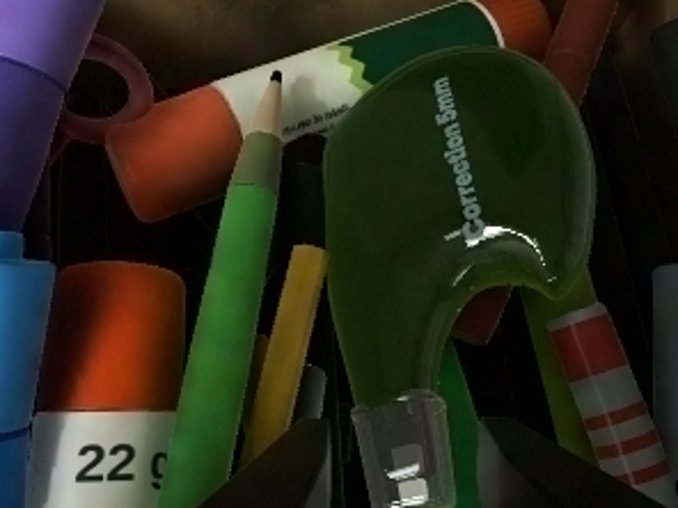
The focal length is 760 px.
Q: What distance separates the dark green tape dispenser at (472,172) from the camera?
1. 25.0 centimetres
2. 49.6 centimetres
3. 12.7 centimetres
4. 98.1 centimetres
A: 3
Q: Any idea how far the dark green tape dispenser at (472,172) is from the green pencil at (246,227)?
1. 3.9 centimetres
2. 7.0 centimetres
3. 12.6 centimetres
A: 1
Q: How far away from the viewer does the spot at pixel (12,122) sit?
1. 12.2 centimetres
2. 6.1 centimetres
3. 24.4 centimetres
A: 1
